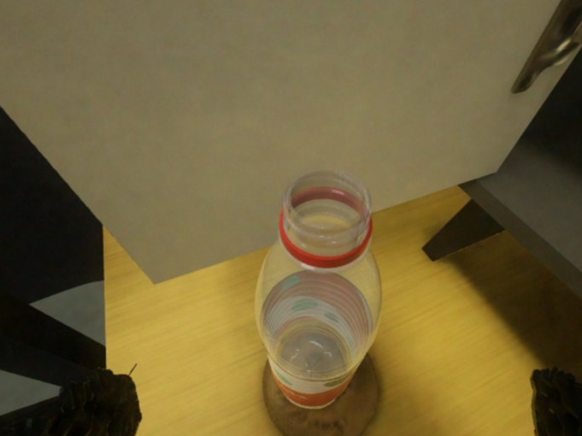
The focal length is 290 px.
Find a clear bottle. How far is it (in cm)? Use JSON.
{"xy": [331, 233], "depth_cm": 8.0}
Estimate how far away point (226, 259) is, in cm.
18.1
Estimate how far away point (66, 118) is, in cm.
9.3
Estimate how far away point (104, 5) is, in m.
0.077
